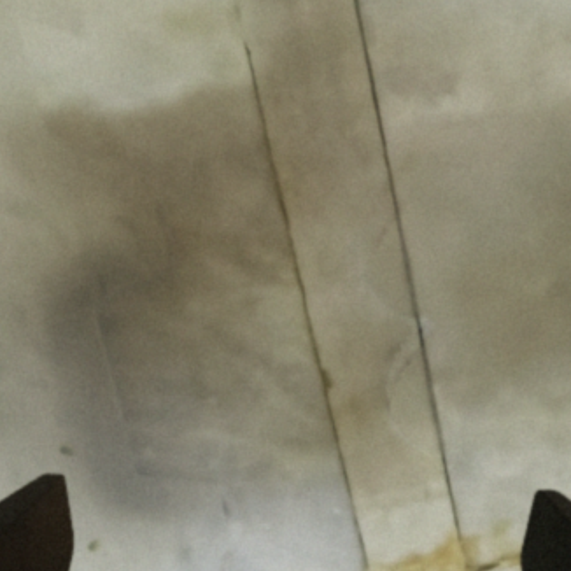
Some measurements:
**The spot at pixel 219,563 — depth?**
62.4cm

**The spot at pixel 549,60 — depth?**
59.5cm

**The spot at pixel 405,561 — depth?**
63.6cm

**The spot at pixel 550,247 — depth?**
61.2cm

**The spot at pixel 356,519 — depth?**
62.8cm

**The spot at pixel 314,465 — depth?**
62.0cm

